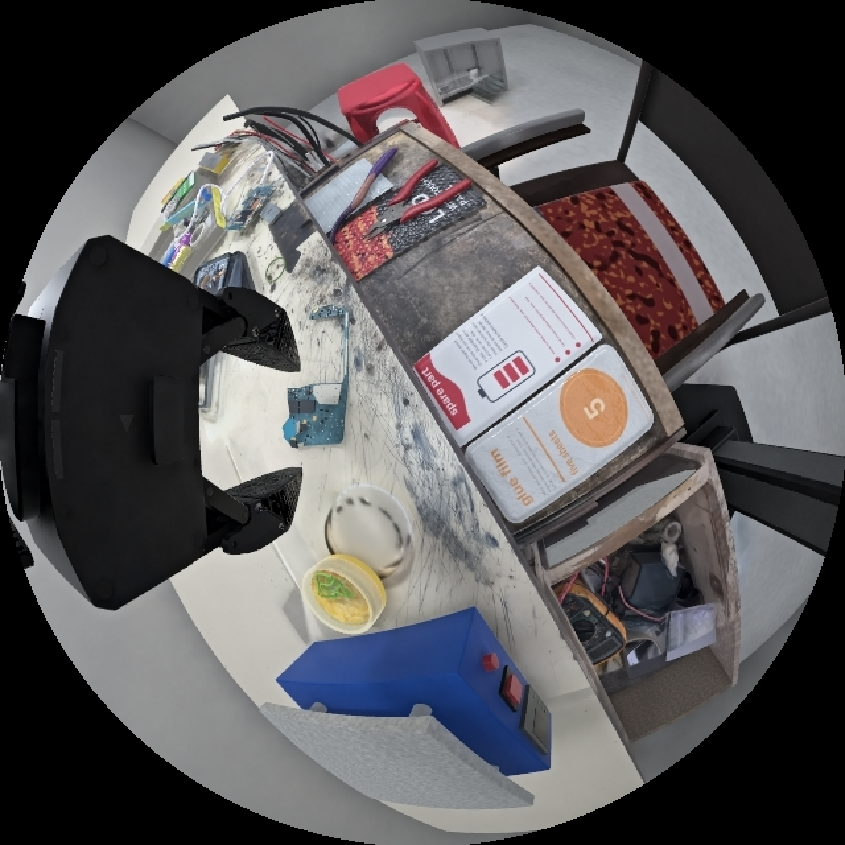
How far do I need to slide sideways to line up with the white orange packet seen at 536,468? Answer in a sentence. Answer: The left-right offset of the white orange packet seen at 536,468 with respect to the end effector is 18.7 centimetres to the right.
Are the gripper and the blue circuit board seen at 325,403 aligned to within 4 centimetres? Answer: yes
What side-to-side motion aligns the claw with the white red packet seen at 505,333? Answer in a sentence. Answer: Measured sideways from the fingers, the position of the white red packet seen at 505,333 is 16.0 centimetres to the right.
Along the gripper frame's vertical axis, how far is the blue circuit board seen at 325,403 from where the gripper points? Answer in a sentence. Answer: The TCP, moving up or down in the gripper frame to center on the blue circuit board seen at 325,403, needs to go 1.2 centimetres up.
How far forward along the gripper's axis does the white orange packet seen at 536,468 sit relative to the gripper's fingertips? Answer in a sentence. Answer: The forward offset of the white orange packet seen at 536,468 from the gripper's fingertips along the gripper's axis is 5.6 centimetres.
